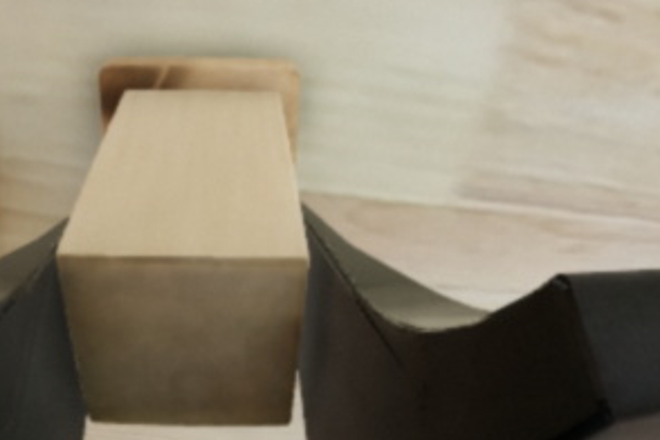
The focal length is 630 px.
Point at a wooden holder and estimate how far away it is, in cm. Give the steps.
Position in the image: (196, 315)
Opposite edges: (56, 258), (309, 258)
Size in pixels = 309 - 56 = 253 px
True size ≈ 4.2 cm
Depth = focal length * true size / size in pixels = 630 * 4.2 / 253 = 10.5 cm
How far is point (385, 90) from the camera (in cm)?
17.9
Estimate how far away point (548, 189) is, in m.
0.198
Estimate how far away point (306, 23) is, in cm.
16.9
